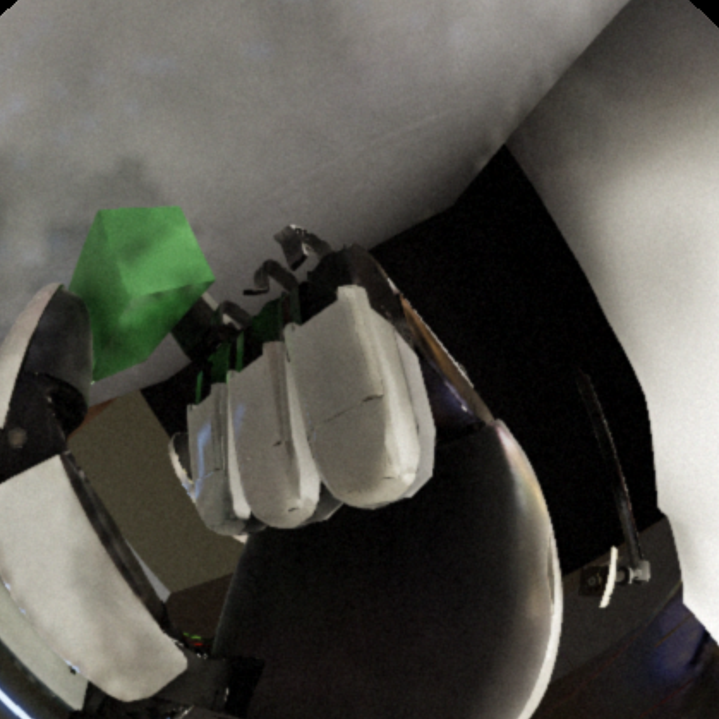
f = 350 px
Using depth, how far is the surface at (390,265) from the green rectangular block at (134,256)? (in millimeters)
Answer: Approximately 668 mm.
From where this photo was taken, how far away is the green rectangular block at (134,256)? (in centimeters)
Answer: Approximately 7.2 cm.
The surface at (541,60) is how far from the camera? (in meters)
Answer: Approximately 0.146 m.
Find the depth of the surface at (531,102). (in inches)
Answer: Approximately 8.4 in.
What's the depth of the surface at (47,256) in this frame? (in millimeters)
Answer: Approximately 100 mm.
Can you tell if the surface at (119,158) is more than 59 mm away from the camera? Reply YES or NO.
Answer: YES.
